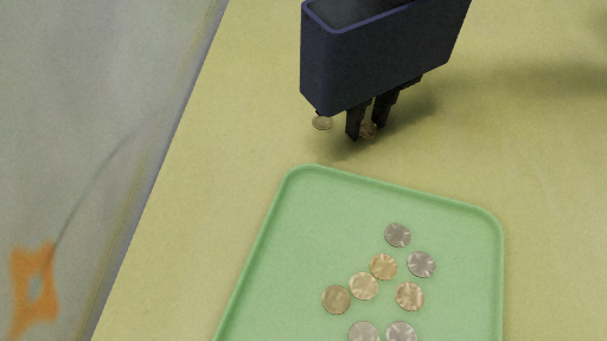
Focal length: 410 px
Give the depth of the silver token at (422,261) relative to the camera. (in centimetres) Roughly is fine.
It's 34cm away.
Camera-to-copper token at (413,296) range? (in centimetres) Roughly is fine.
Its depth is about 33cm.
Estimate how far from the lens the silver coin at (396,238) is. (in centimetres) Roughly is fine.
I'd say 36cm.
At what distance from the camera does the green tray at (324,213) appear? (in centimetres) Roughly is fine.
It's 37cm away.
